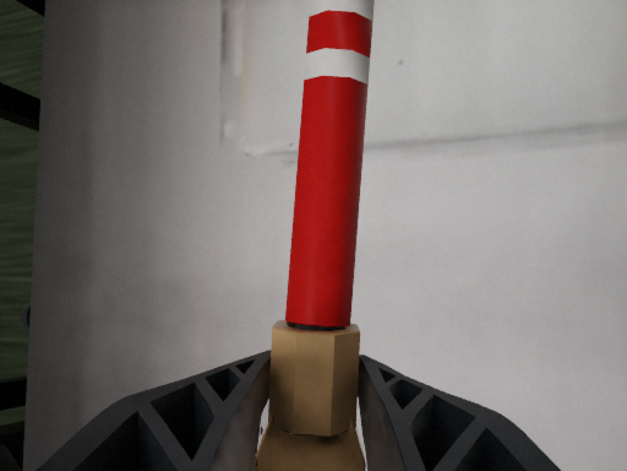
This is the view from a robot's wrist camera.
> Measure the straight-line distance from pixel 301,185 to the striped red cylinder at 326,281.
0.7 in
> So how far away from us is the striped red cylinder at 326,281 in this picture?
4.1 in
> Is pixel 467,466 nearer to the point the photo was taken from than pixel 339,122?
yes
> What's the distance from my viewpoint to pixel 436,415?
3.5 in
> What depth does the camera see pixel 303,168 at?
4.3 in
